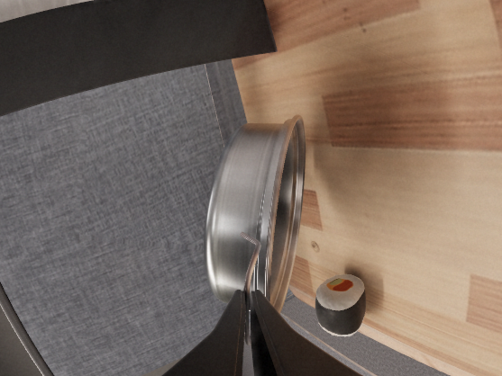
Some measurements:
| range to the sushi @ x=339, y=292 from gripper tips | 4.2 inches |
